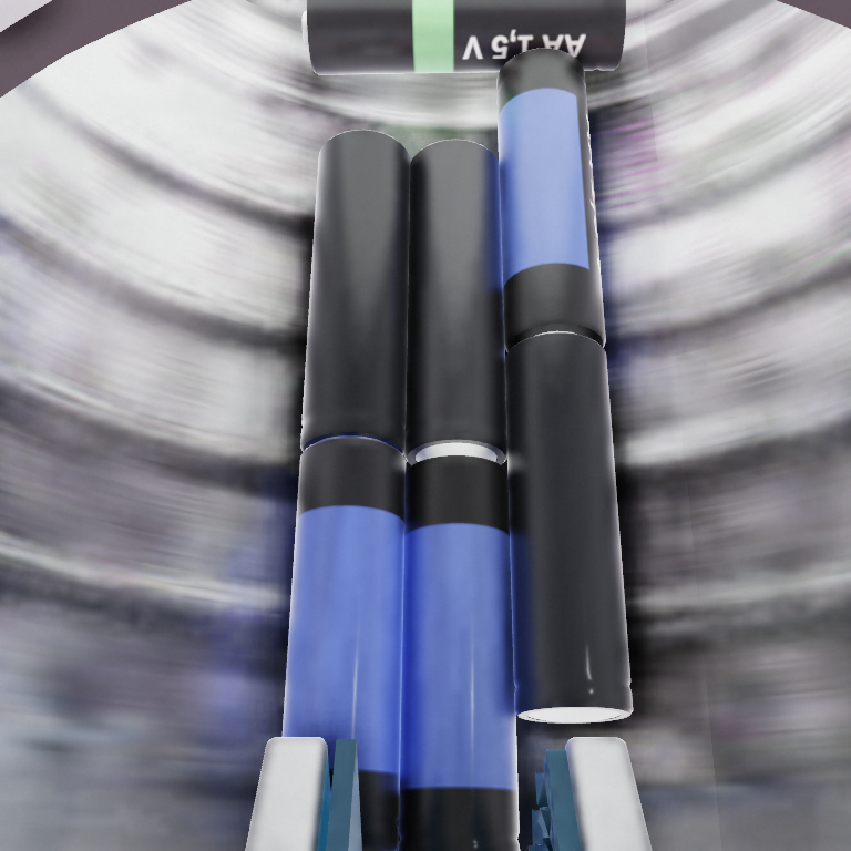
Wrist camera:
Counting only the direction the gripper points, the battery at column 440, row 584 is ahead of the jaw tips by 1.0 inches.
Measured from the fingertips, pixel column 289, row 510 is 1.9 inches away.
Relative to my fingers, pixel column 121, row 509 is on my left.
